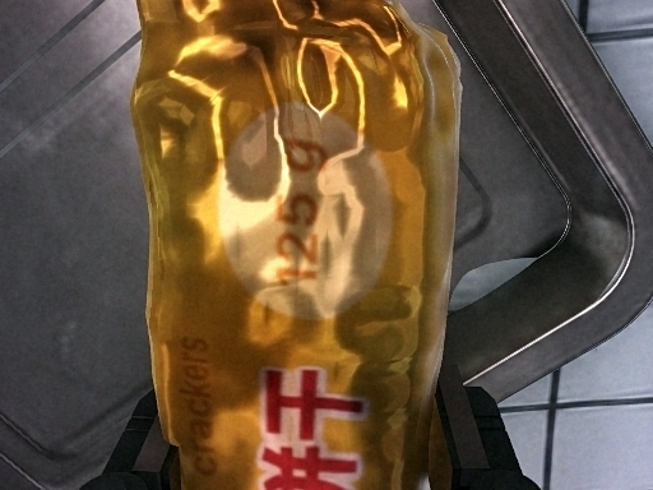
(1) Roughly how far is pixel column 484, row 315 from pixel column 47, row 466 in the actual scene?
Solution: ~14 centimetres
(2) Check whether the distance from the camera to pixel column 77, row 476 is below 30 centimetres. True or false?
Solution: True
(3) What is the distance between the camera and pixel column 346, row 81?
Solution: ~10 centimetres
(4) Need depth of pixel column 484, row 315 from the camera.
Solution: ~20 centimetres
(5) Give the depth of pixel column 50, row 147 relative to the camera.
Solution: ~19 centimetres
